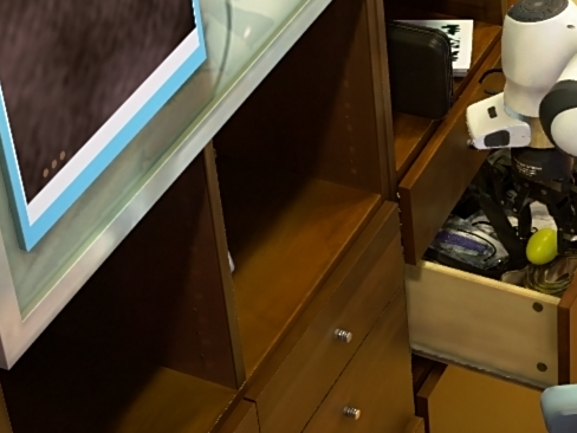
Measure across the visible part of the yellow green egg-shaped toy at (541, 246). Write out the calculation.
True size ≈ 4.3 cm
Edge pixels: (540, 229), (542, 263)
Apparent size = √((542 − 540)² + (263 − 229)²) = 34 px
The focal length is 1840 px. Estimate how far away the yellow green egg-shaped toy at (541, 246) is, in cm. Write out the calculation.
Distance = focal length × true size / apparent size = 1840 × 4.3 / 34 = 232.7 cm
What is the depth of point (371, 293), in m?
2.144
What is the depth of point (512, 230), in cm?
235.4
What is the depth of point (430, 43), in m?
2.192
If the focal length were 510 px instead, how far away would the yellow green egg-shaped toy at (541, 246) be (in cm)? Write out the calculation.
Distance = focal length × true size / apparent size = 510 × 4.3 / 34 = 64.5 cm
